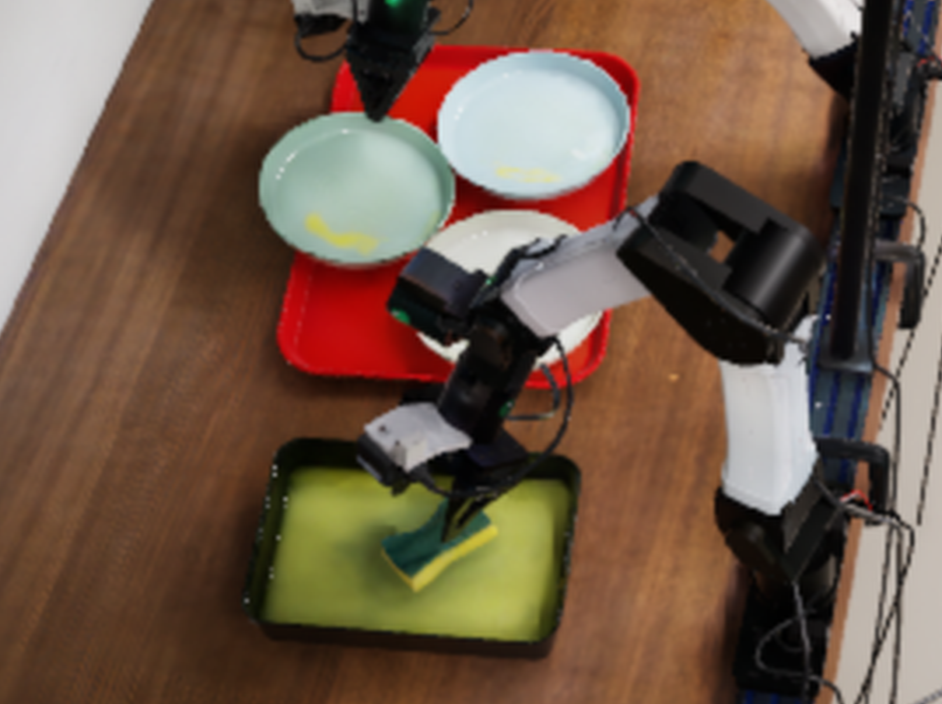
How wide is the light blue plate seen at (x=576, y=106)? 0.18 meters
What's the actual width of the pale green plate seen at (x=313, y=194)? 0.19 meters
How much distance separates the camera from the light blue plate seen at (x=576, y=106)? 2.33 meters
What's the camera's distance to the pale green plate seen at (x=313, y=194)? 2.28 meters
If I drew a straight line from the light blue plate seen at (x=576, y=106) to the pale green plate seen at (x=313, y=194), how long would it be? 0.27 meters
